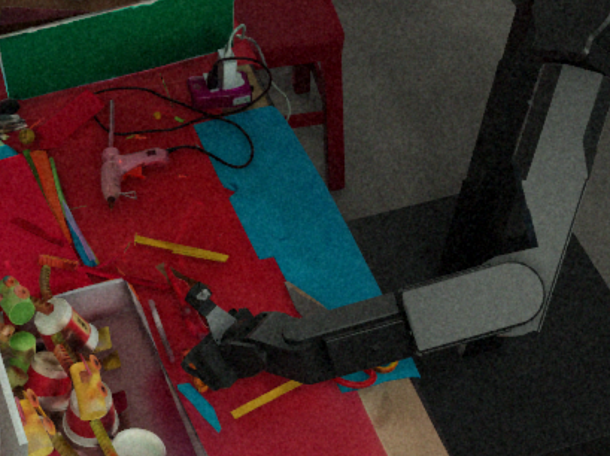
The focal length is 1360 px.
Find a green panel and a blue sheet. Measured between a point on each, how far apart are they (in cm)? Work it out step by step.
Green panel: at (130, 51), depth ≈ 227.2 cm
Blue sheet: at (306, 213), depth ≈ 212.6 cm
Gap in the image plane ≈ 39.1 cm
Depth gap = 227.2 − 212.6 = 14.6 cm
Straight-line distance = √(gap in the image plane² + depth gap²) = √(39.1² + 14.6²) = 41.7 cm
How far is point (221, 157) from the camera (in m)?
2.200
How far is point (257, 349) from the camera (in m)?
1.754
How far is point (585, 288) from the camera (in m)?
2.649
